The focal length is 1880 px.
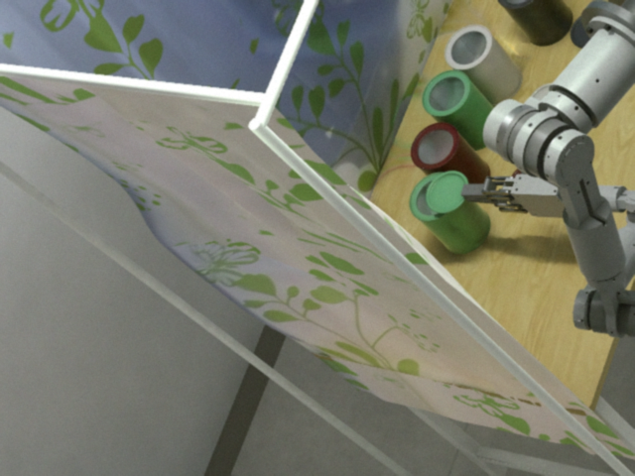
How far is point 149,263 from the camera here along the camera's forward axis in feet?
14.005

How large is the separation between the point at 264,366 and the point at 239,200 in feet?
2.285

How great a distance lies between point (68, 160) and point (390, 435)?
101.5 cm

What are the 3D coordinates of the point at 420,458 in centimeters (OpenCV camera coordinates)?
(23.6, 50.8, 432.6)

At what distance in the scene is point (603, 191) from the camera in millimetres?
3255

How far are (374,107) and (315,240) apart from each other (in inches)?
27.16

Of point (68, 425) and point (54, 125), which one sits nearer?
point (54, 125)

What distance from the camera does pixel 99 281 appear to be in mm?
4146

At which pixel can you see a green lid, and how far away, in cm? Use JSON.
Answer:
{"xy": [442, 196], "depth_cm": 347.8}

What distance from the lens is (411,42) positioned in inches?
148.38

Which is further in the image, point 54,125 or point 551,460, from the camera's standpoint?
point 551,460

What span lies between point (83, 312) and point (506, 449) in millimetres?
992

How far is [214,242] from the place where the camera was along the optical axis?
3.243 meters

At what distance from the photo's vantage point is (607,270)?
9.427ft

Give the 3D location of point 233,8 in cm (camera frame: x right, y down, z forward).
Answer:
(-14.9, -40.7, 332.9)

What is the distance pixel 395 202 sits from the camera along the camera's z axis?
3.733 meters

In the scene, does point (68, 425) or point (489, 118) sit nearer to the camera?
point (489, 118)

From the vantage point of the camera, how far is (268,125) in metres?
2.546
